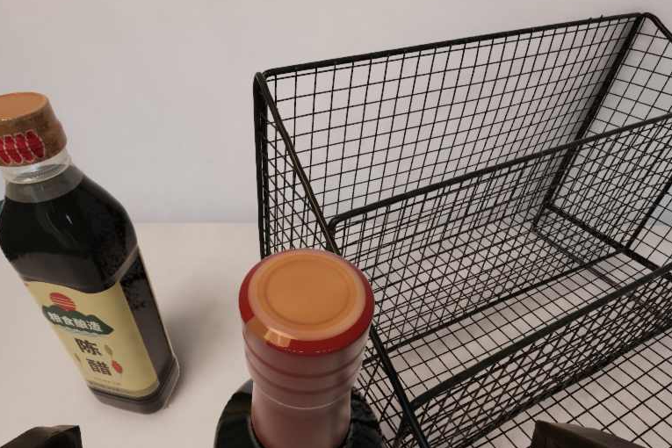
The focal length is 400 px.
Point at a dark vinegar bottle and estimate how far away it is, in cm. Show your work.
Position in the image: (121, 336)
Edges: (24, 284), (130, 217)
Size in pixels = sqrt((130 - 24)^2 + (284 - 217)^2) = 125 px
True size ≈ 7.0 cm
Distance from the camera = focal length * true size / size in pixels = 400 * 7.0 / 125 = 22.4 cm
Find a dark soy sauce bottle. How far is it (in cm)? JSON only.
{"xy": [327, 303], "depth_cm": 8.8}
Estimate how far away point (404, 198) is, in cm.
20.2
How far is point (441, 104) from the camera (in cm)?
39.4
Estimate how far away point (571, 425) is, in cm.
6.2
